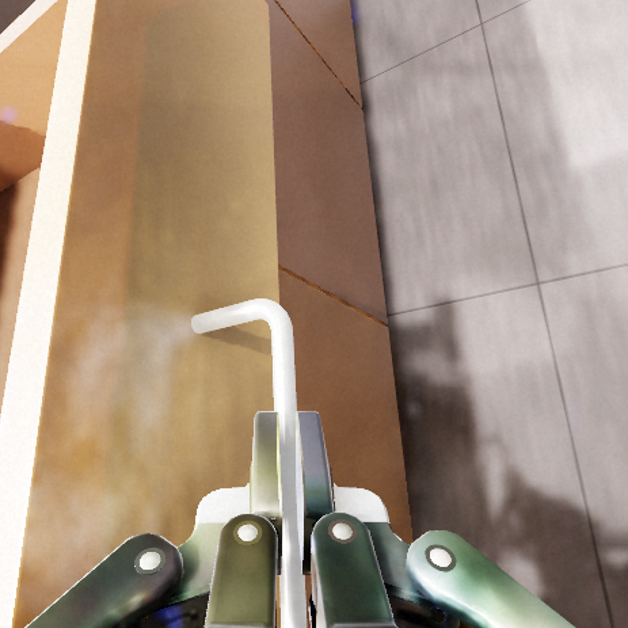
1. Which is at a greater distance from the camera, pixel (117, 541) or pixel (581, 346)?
pixel (581, 346)
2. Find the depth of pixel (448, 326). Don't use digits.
nine hundred seventy-two millimetres
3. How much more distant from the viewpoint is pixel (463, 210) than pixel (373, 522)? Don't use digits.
eight hundred ninety-six millimetres
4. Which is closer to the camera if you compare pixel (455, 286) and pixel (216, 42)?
pixel (216, 42)
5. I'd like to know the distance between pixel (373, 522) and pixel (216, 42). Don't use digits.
two hundred nine millimetres
